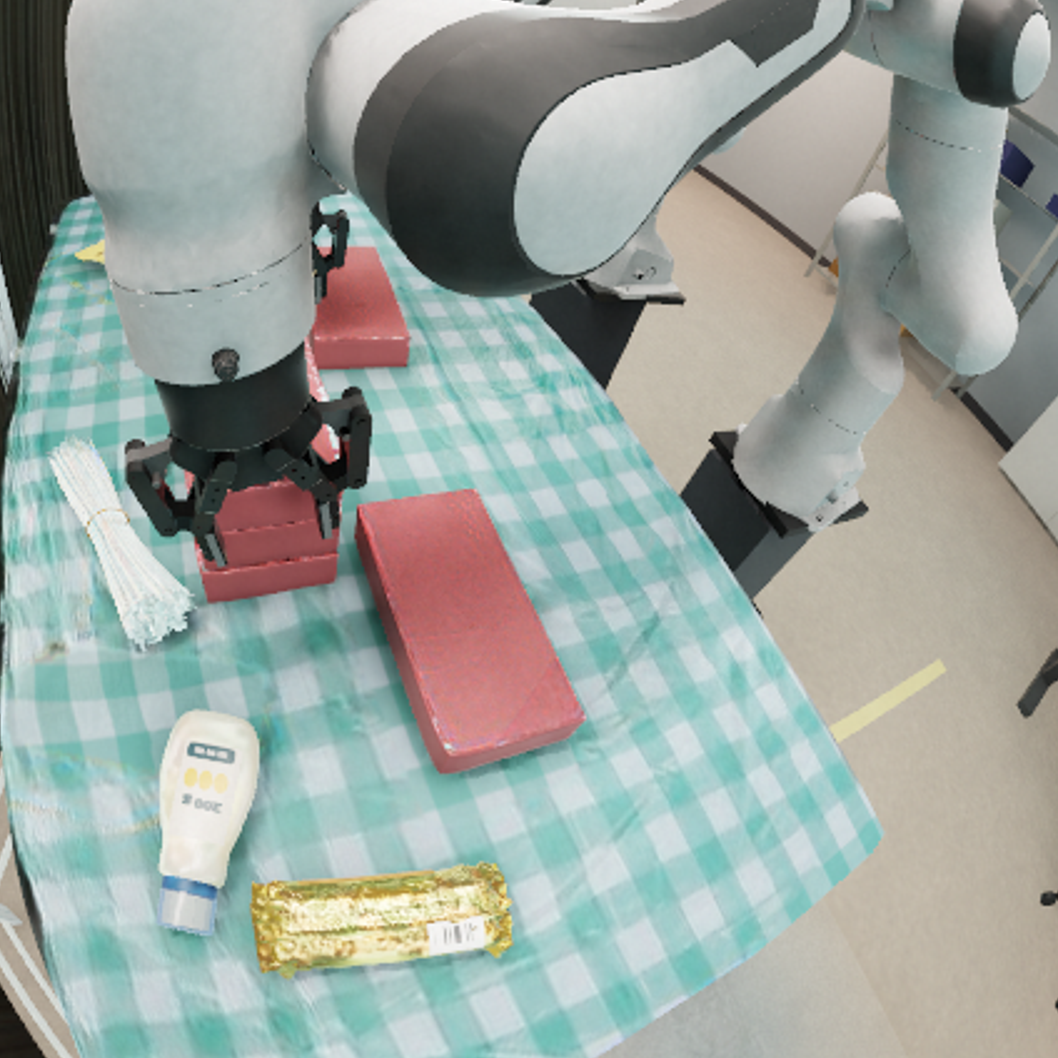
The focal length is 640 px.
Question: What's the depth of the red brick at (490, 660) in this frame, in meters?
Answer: 0.482 m

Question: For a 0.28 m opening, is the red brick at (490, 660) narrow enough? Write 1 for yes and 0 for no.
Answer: 1

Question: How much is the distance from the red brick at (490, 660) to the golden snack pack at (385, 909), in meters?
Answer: 0.201 m

